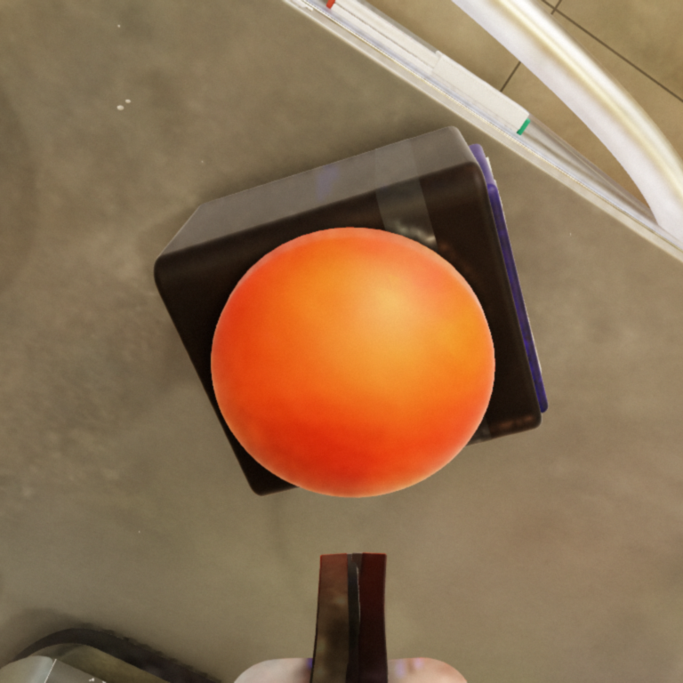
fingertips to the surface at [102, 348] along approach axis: 18.6cm
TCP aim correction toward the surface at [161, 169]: left 7.8cm; up 7.8cm
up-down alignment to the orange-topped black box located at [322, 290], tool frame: up 4.8cm
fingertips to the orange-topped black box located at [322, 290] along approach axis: 6.9cm
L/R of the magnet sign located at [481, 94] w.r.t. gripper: right
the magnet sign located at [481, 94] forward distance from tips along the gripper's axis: 21.1cm
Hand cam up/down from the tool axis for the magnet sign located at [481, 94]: up
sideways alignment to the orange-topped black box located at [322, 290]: left 0.9cm
